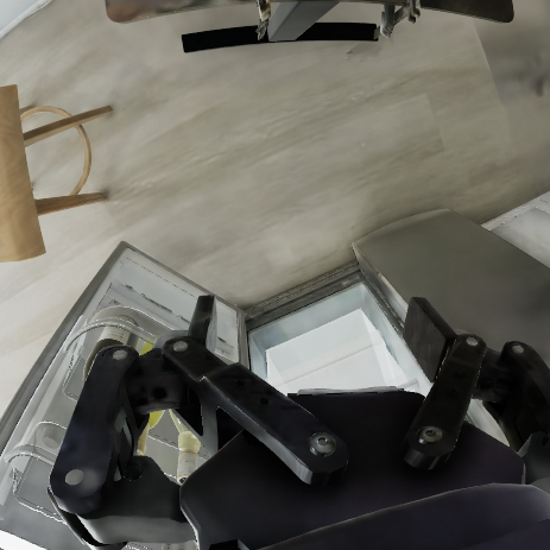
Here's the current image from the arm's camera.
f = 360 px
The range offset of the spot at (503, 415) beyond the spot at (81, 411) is 0.030 m.
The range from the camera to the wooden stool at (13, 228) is 0.581 m.
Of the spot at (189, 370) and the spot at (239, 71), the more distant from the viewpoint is the spot at (239, 71).
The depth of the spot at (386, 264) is 1.054 m.
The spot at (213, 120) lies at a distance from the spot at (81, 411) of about 1.151 m.
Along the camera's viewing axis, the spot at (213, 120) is 1.088 m out.
